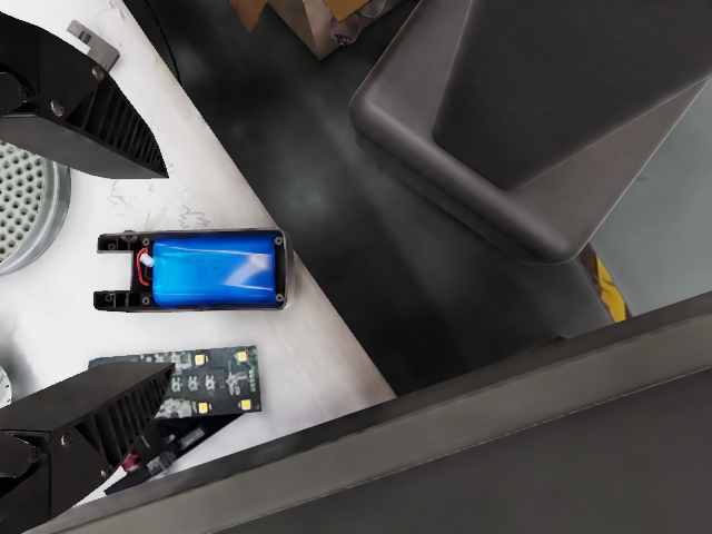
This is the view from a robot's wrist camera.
[request] distance camera the black housing located at (265, 253)
[reply] 0.233m
[request] Find the distance between the small bracket located at (105, 51) and the camera.
[reply] 0.256m
[request] Work out how far the spot at pixel (659, 517) is from the camera's viewpoint.
[reply] 0.169m
[request] Please tell me whether the spot at pixel (307, 303) or the spot at pixel (413, 528) is farther from the camera.
[reply] the spot at pixel (307, 303)
[request] does the spot at pixel (356, 437) sit further than 0.32m away from the lens
(yes/no)
[reply] no
[request] Quick one: depth of the spot at pixel (648, 357)?
[reply] 0.153m
[request] Where along the depth axis is the spot at pixel (628, 309), counting from the camera?
[reply] 0.935m
[request] The small bracket located at (105, 51) from the black housing located at (265, 253), distance?
[reply] 0.158m
